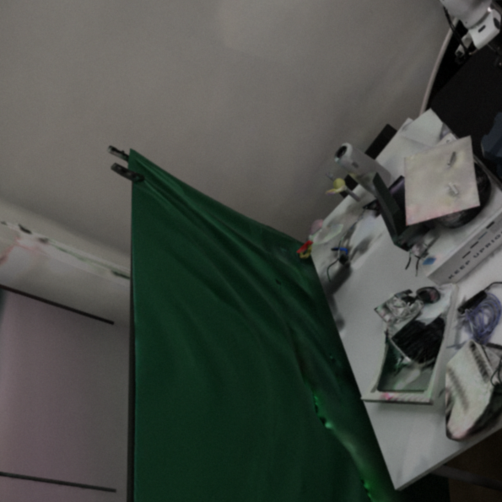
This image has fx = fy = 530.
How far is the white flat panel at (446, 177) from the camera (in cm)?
156.8
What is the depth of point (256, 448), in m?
1.38
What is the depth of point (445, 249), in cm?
160.9
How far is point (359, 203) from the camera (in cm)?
218.3
